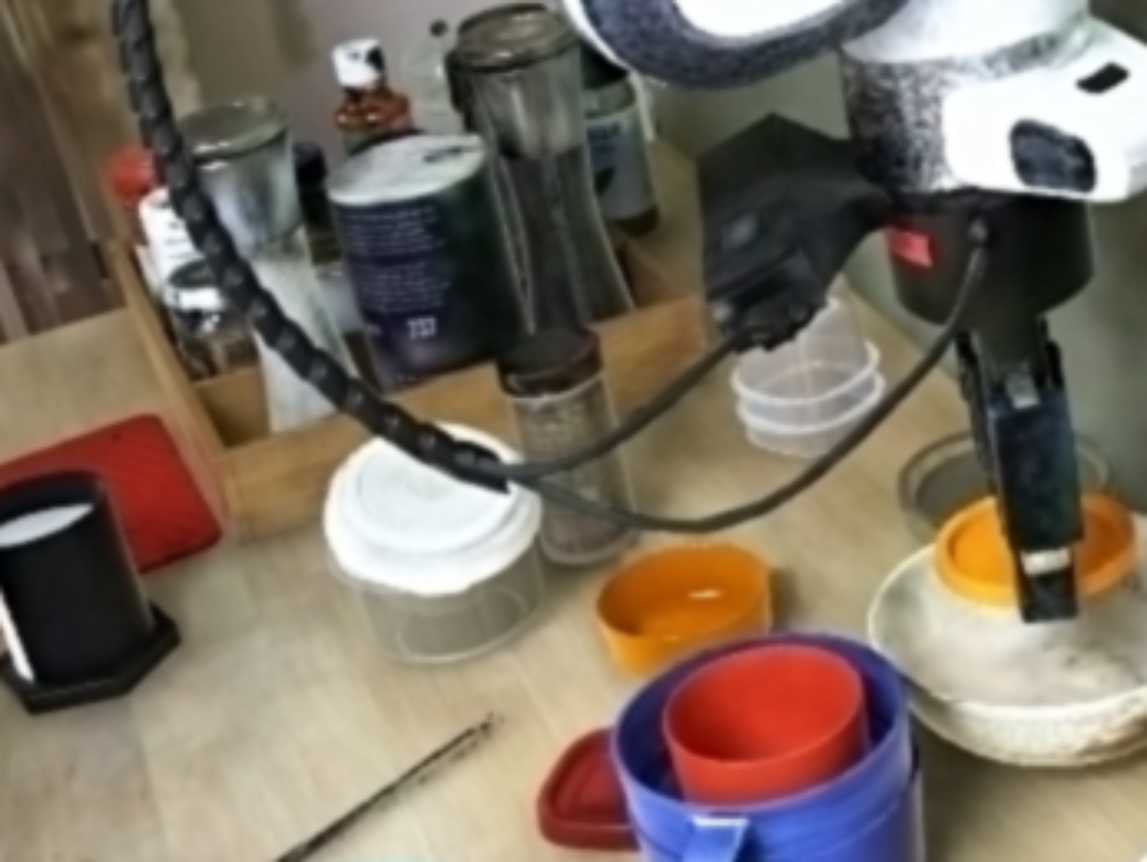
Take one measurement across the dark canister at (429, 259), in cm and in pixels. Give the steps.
True size: about 12.8 cm
Opposite edges: (398, 139), (459, 371)
Apparent size = sqrt((459 - 398)^2 + (371 - 139)^2) = 240 px
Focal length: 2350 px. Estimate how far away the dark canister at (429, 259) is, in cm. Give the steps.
Depth = focal length * true size / apparent size = 2350 * 12.8 / 240 = 125.3 cm
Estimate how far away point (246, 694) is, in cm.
106.1
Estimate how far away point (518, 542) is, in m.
1.03
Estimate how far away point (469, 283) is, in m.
1.19
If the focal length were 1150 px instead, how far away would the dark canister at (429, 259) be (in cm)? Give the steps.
Depth = focal length * true size / apparent size = 1150 * 12.8 / 240 = 61.3 cm
